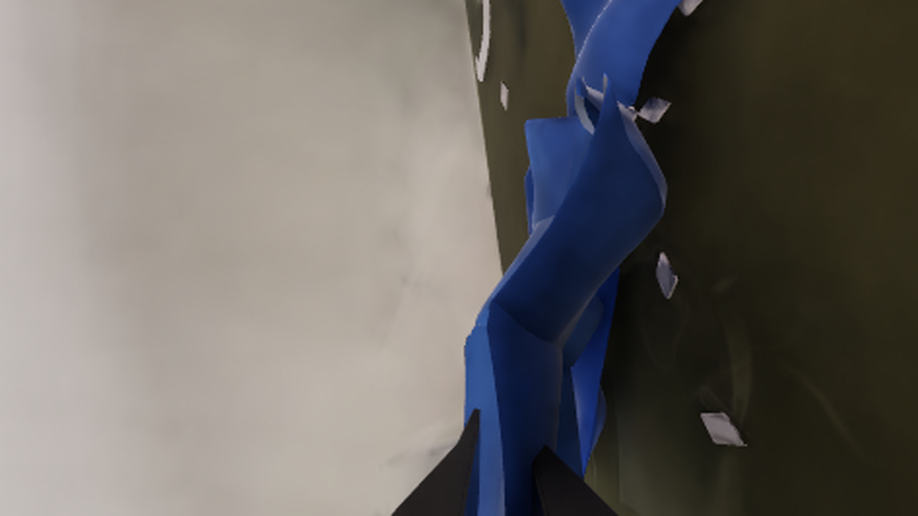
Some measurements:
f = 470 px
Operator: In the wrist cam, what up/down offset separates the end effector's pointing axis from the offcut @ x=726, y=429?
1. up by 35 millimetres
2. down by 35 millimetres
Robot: 2. down by 35 millimetres
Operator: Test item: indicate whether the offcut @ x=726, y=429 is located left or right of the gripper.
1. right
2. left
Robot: 1. right
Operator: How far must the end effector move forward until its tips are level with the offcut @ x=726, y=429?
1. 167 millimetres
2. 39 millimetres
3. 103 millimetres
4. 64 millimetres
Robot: 4. 64 millimetres
